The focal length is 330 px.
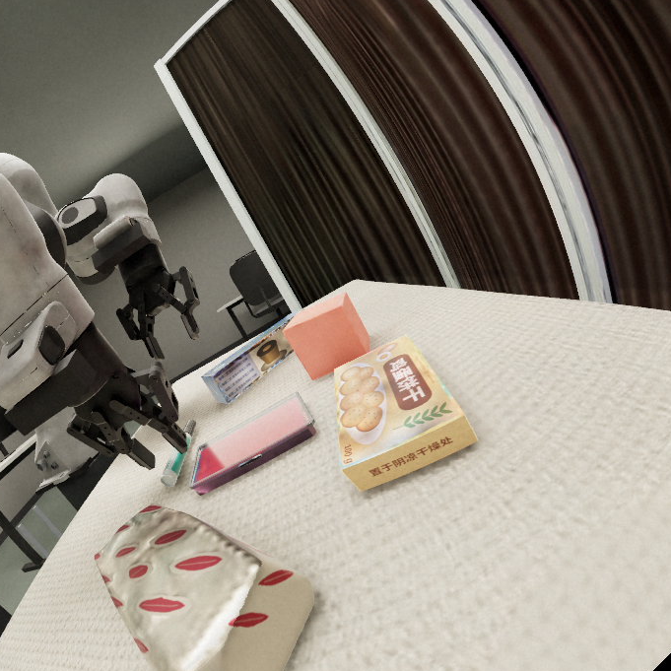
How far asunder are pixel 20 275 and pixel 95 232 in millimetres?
305

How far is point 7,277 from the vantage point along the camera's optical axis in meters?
0.160

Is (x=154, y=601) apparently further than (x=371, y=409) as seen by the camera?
No

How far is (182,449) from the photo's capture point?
0.319 metres

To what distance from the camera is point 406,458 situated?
0.173 metres

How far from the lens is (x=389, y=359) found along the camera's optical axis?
10.86 inches

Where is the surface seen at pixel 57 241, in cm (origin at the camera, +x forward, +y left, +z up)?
(26.8, 30.7, 10.1)

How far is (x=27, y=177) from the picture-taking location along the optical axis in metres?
0.382

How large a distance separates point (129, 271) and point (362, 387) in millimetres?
387

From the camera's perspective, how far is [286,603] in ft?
0.346

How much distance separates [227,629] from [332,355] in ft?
0.989

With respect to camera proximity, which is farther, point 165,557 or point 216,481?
point 216,481

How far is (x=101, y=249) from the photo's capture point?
14.96 inches

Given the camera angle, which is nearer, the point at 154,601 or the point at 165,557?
the point at 154,601

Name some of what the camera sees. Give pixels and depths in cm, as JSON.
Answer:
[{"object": "salmon pink cube", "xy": [324, 351], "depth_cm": 37.0}, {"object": "foil snack package", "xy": [223, 637], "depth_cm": 8.1}, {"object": "flat case", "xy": [256, 447], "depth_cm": 26.3}, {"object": "yellow snack box", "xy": [370, 389], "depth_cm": 24.4}, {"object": "long blue box", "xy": [227, 385], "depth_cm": 45.8}]

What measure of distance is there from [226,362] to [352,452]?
0.348m

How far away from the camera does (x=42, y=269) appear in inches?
7.45

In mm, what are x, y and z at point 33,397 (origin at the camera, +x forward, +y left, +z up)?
(170, 219, -49)
